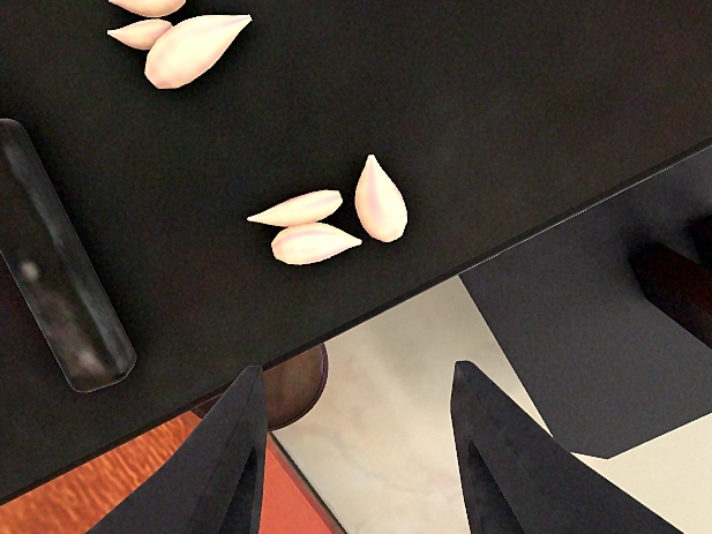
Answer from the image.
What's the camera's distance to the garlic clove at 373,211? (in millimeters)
195 millimeters
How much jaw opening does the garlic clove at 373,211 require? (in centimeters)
1.8 centimeters
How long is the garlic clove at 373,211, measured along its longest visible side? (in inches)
1.2 inches
